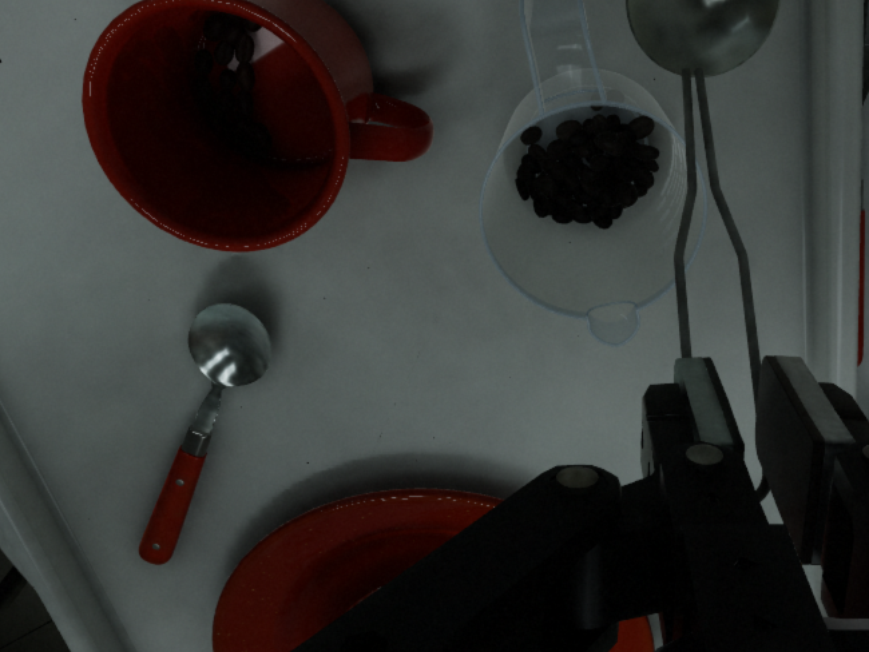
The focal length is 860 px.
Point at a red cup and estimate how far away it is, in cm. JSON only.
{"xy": [313, 95], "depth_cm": 37.1}
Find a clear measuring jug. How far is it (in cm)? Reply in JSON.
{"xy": [559, 63], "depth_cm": 29.6}
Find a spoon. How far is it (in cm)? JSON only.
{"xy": [233, 346], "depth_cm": 43.0}
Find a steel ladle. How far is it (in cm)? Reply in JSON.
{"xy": [729, 8], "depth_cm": 21.0}
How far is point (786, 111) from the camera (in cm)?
37.8
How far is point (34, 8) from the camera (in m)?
0.357
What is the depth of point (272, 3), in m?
0.312
